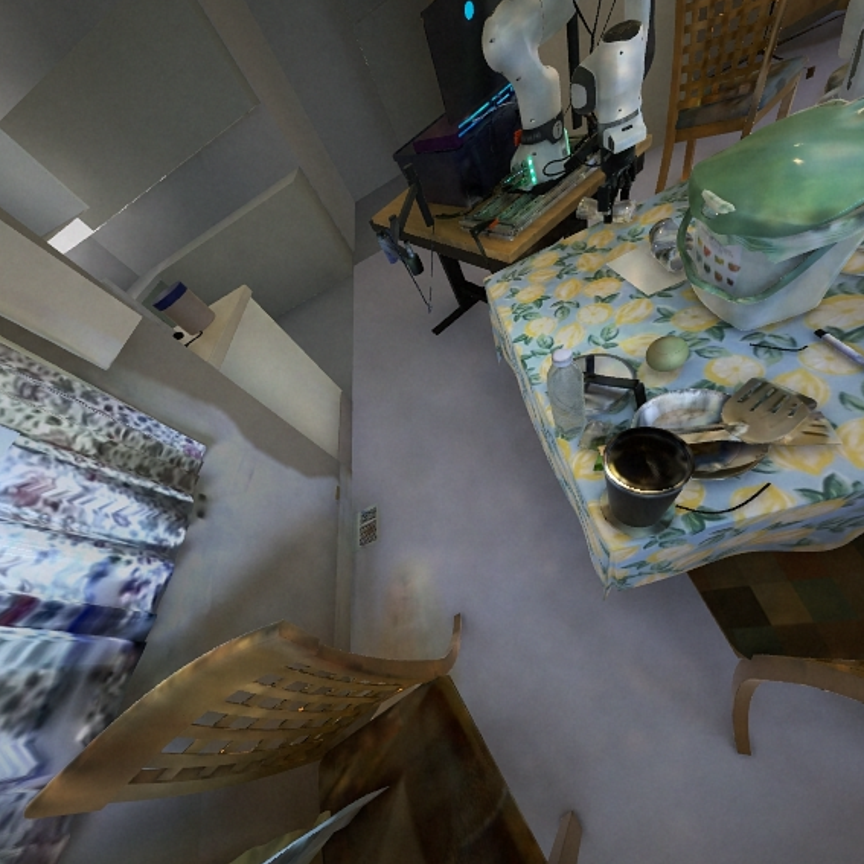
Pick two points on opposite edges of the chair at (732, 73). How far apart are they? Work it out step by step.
Real size: about 62.8 cm
Edge pixels: (672, 69), (799, 79)
Size in pixels = sqrt((799 - 672)^2 + (79 - 69)^2) = 127 px
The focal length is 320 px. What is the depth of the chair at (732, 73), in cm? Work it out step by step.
Depth = focal length * real size / size in pixels = 320 * 62.8 / 127 = 158.2 cm
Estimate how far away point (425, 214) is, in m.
1.214
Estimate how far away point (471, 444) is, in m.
1.645
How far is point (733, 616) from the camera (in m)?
0.615
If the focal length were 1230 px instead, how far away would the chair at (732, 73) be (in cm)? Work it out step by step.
Depth = focal length * real size / size in pixels = 1230 * 62.8 / 127 = 608.2 cm
